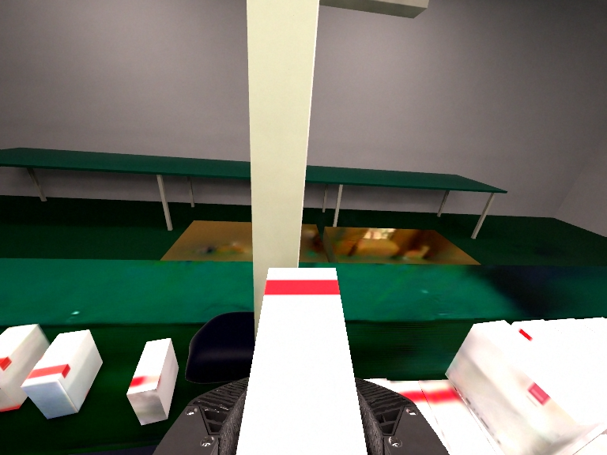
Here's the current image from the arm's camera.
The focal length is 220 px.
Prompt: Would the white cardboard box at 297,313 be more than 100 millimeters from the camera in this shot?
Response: yes

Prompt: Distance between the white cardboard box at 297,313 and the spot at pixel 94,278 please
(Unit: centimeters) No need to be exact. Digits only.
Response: 118

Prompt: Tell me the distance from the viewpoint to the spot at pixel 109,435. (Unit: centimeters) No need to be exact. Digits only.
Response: 51

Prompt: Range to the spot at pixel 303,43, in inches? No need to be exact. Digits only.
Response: 7

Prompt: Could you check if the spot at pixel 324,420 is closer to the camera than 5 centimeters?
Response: no

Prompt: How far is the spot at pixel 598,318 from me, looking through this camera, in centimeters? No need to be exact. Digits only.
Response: 39

